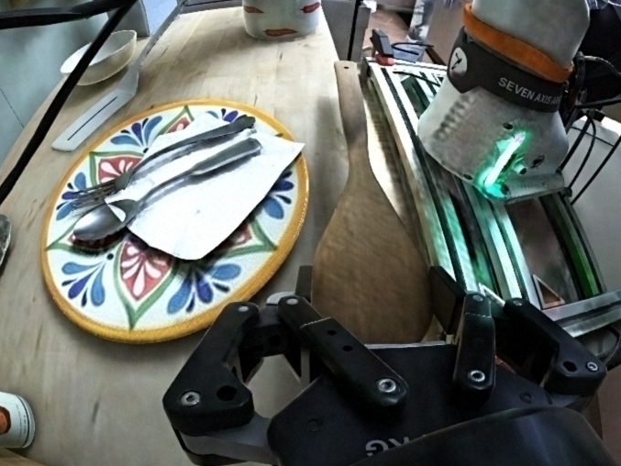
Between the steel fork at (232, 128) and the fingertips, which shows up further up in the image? The steel fork at (232, 128)
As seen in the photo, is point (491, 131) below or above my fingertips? Above
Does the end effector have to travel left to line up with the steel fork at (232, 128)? Yep
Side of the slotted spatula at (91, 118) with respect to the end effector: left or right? left
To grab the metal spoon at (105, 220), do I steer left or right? left
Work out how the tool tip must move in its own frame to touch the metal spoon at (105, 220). Left by 0.219 m, up by 0.018 m and forward by 0.070 m
